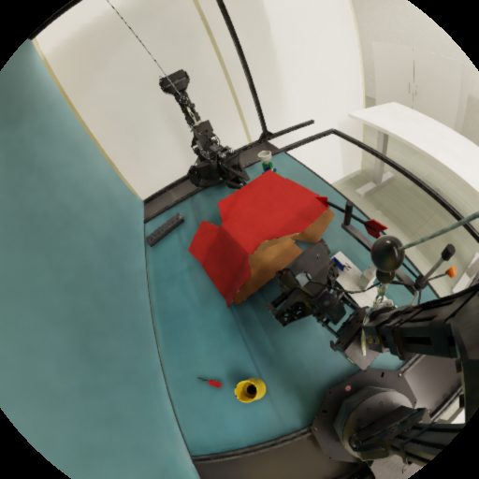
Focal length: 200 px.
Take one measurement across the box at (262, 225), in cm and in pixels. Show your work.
Real span: about 36.1 cm
Endpoints: (205, 271), (308, 189)
Span in the image = sqrt((308 - 205)^2 + (271 - 189)^2) = 132 px
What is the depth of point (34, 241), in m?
0.245
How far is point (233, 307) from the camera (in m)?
0.478
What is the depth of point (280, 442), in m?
0.251
